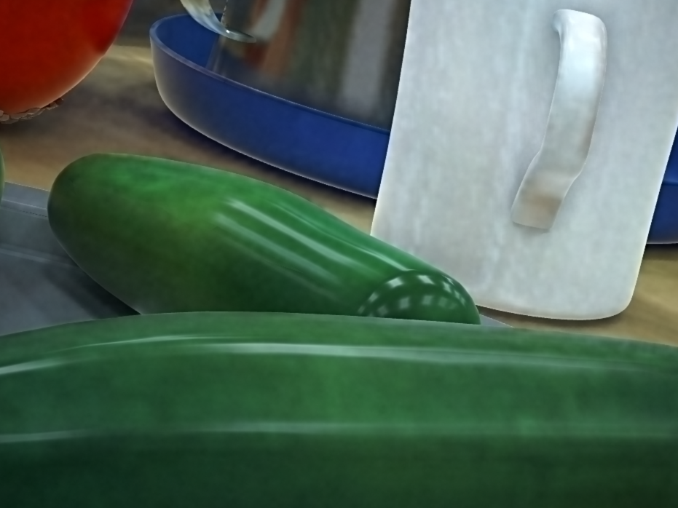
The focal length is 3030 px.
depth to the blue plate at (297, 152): 0.80 metres
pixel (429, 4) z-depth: 0.71 metres
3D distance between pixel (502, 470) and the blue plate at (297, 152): 0.34 metres
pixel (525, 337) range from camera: 0.49 metres
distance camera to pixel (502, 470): 0.47 metres
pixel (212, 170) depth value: 0.61 metres
